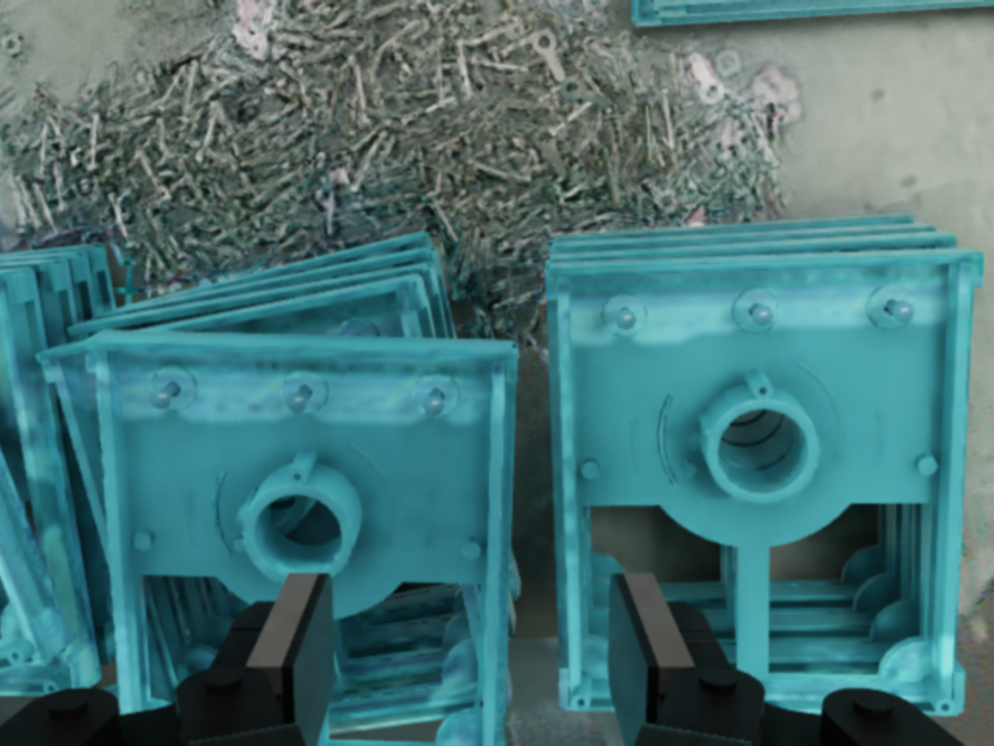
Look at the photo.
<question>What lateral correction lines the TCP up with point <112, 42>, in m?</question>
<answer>0.11 metres to the left.</answer>
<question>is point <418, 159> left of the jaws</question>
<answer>Yes.</answer>
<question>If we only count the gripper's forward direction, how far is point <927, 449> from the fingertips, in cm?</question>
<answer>8 centimetres.</answer>
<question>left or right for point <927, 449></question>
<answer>Right.</answer>
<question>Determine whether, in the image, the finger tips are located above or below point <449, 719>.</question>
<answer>Above.</answer>
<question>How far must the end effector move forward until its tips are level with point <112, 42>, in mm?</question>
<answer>165 millimetres.</answer>
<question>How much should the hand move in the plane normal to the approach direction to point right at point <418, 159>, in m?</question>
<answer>0.01 metres to the left and 0.08 metres up.</answer>
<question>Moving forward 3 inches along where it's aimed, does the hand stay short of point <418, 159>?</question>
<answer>Yes.</answer>
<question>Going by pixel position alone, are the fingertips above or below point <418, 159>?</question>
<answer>Below.</answer>
